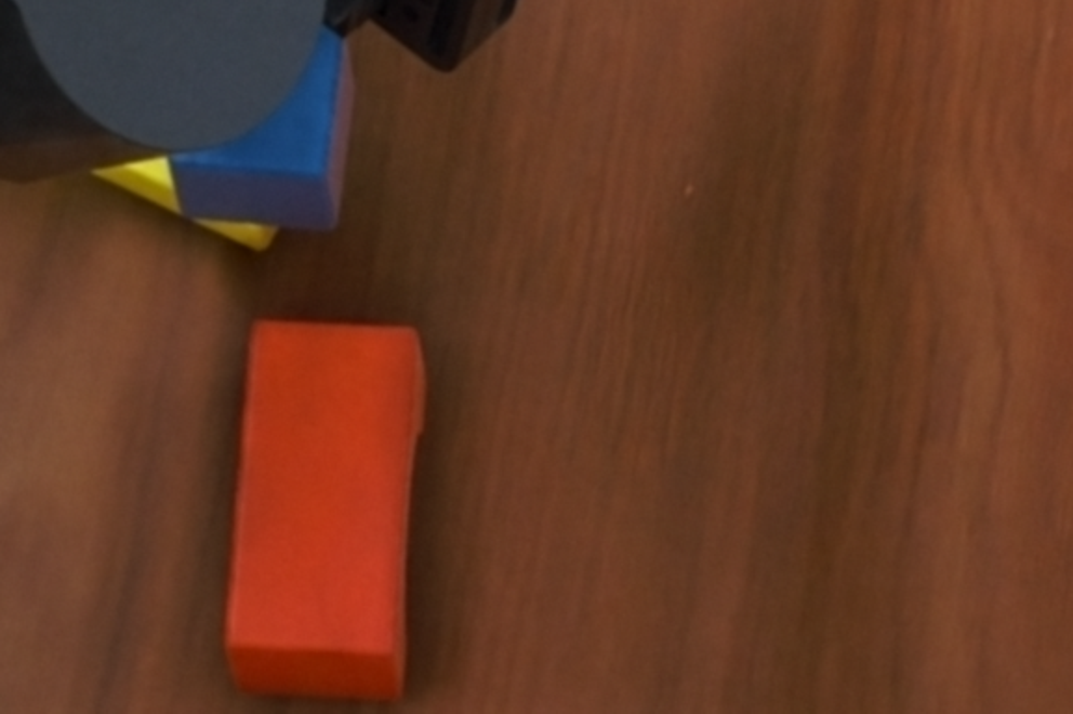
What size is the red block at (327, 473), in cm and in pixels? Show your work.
Real span ≈ 6.5 cm
Edges: (311, 695), (339, 323)
Span in pixels = √((339 - 311)² + (695 - 323)²) = 373 px
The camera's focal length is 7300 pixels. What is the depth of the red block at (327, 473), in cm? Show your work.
Distance from the camera = focal length × real span / span in pixels = 7300 × 6.5 / 373 = 127.2 cm
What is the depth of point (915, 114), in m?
1.33
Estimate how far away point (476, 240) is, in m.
1.32
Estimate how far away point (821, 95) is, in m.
1.33
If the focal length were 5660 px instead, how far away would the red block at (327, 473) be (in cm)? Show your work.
Distance from the camera = focal length × real span / span in pixels = 5660 × 6.5 / 373 = 98.6 cm
